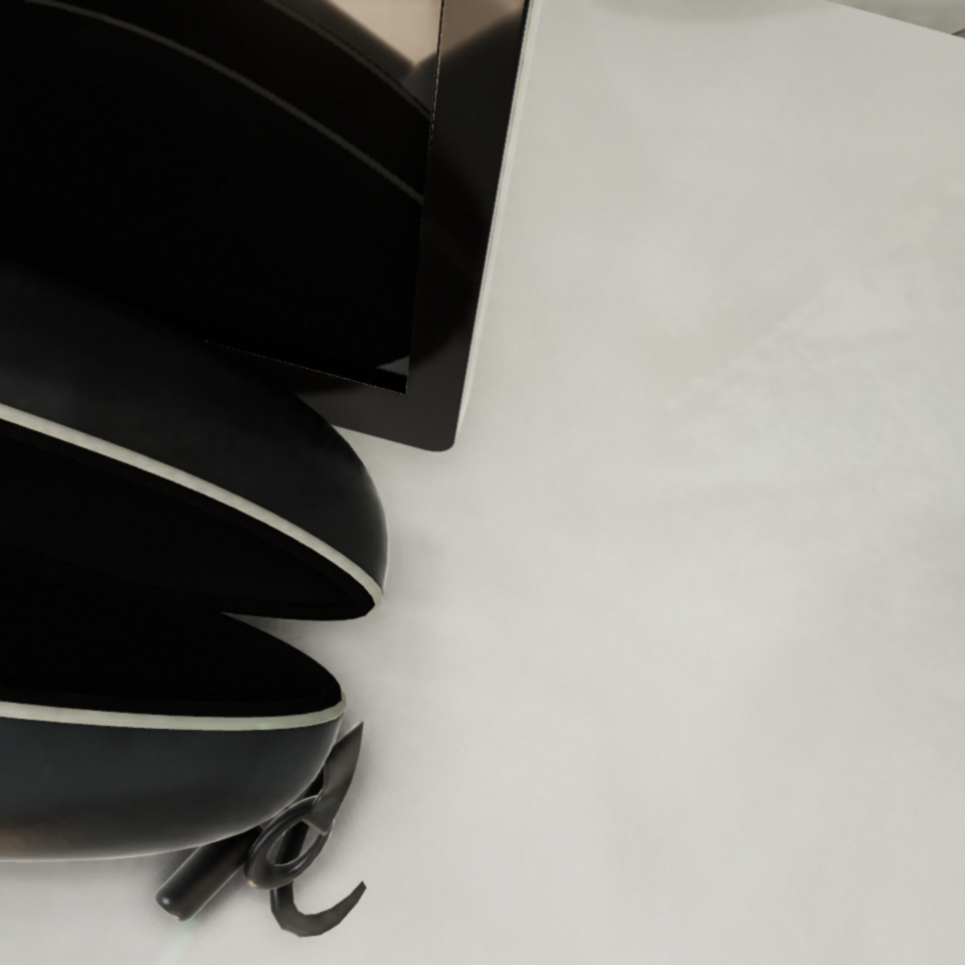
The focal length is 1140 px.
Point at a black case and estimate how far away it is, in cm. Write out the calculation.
Pixel: (41, 442)
Endpoints: (105, 859), (142, 311)
Size in pixels = √((142 - 105)² + (859 - 311)²) = 549 px
Physical size ≈ 8.1 cm
Depth = focal length × physical size / size in pixels = 1140 × 8.1 / 549 = 16.8 cm
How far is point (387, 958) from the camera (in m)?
0.197
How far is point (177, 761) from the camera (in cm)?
16.4
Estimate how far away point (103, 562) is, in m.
0.206
